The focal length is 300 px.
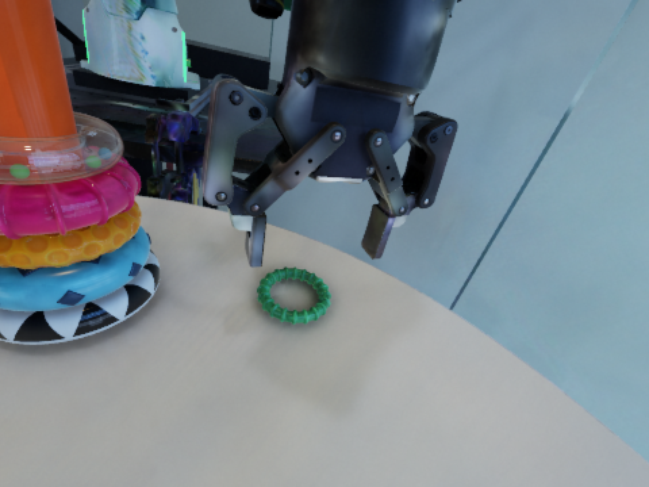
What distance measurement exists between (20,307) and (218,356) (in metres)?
0.109

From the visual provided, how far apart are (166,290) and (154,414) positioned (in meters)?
0.100

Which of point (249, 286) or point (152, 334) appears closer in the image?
point (152, 334)

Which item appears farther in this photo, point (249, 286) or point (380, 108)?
point (249, 286)

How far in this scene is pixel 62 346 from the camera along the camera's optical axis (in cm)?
18.1

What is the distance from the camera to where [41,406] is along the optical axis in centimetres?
15.3

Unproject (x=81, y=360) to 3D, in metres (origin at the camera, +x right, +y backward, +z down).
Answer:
(-0.147, -0.177, 0.071)

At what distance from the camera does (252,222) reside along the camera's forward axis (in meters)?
0.172

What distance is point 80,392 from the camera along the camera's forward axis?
162mm

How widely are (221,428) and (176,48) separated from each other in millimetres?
563

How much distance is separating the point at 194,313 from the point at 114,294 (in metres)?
0.054

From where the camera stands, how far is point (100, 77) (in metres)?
0.471

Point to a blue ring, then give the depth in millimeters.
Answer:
[69,290], 164 millimeters

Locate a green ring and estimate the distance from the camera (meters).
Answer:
(310, 314), 0.233 meters

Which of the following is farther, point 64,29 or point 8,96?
point 64,29

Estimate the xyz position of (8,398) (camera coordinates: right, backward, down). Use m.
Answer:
(-0.166, -0.153, 0.082)

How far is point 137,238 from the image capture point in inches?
8.02

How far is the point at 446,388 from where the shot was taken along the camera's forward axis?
0.213m

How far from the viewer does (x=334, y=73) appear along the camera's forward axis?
127 mm
